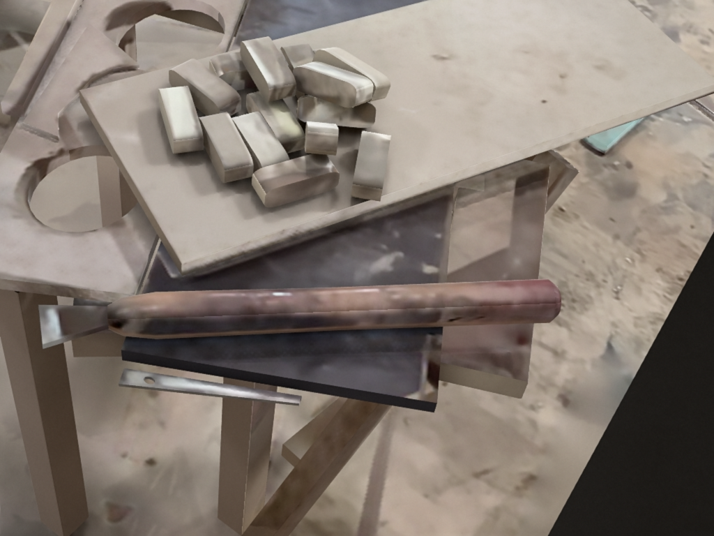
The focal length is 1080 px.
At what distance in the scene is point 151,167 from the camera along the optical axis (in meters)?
0.821

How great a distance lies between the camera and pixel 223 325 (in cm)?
72.3

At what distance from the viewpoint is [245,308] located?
2.374 ft

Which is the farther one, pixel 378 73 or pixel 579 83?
pixel 579 83

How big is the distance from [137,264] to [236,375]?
0.411 ft

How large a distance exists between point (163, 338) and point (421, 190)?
0.243 meters

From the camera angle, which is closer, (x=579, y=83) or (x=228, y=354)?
(x=228, y=354)

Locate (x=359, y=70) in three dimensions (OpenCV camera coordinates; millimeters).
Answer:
(2, -156, 851)

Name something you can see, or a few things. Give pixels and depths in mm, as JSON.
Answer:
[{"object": "wood block", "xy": [331, 77], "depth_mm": 834}, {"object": "thin metal strip", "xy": [240, 393], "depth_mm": 728}, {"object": "wooden block", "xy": [316, 144], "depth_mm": 799}, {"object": "thin board offcut", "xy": [100, 53], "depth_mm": 935}]

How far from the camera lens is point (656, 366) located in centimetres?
60.2

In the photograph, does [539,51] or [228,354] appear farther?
[539,51]

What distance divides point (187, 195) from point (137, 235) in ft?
0.159

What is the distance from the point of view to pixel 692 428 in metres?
0.613

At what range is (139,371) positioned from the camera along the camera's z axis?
72.9cm

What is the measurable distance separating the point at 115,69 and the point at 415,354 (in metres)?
0.382

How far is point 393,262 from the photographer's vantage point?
2.642ft

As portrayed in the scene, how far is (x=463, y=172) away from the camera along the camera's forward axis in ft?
2.838

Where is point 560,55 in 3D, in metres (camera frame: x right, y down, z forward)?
(0.185, -0.192, 0.973)
